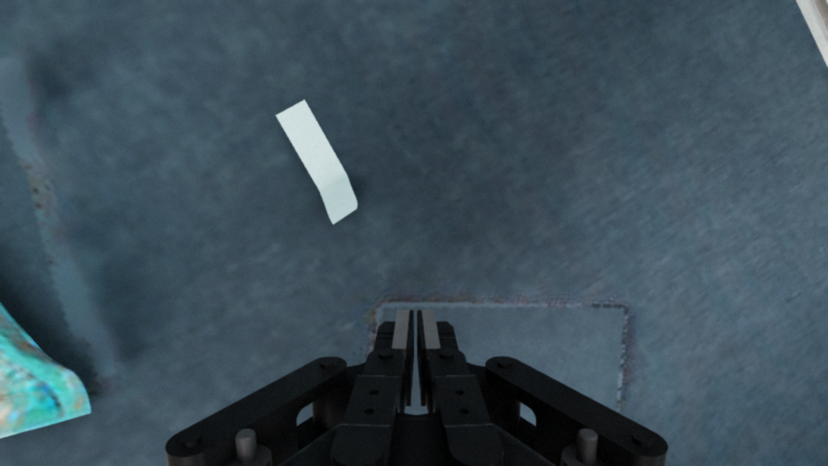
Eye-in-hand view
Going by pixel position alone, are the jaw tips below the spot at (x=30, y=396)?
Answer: no
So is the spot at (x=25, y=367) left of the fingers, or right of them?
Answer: left
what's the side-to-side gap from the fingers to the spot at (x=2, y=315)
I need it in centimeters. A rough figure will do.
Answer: left: 22 cm
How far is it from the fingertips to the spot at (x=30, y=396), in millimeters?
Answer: 228 mm
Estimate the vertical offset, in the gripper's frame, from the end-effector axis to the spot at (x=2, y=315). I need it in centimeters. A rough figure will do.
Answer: down: 2 cm
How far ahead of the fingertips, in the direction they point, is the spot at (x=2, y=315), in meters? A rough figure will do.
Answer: 0.07 m
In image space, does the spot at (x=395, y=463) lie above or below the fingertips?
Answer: below
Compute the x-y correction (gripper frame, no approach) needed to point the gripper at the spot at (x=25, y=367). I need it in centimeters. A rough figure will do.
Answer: left: 21 cm, then down: 5 cm
